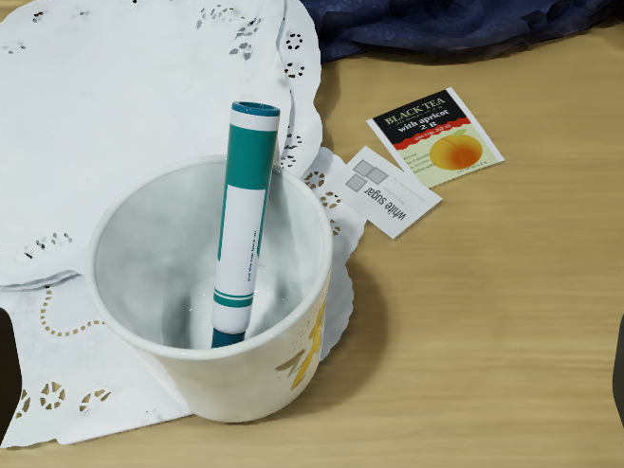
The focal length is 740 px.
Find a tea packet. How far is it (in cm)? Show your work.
Location: (436, 135)
Endpoints: (393, 157), (478, 123)
Apparent span = √((478 - 393)² + (157 - 123)²) = 92 px
True span ≈ 5.6 cm
Distance from the camera = focal length × true span / apparent span = 740 × 5.6 / 92 = 45.0 cm
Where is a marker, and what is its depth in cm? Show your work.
Location: (244, 248)
Endpoints: (233, 334), (256, 102)
Apparent span = √((256 - 233)² + (334 - 102)²) = 233 px
True span ≈ 9.7 cm
Distance from the camera = focal length × true span / apparent span = 740 × 9.7 / 233 = 30.8 cm
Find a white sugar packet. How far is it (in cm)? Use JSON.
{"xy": [367, 191], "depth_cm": 40.4}
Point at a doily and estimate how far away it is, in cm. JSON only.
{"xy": [180, 90], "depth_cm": 44.8}
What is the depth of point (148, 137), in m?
0.427
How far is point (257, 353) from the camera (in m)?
0.266
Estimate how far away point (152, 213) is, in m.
0.314
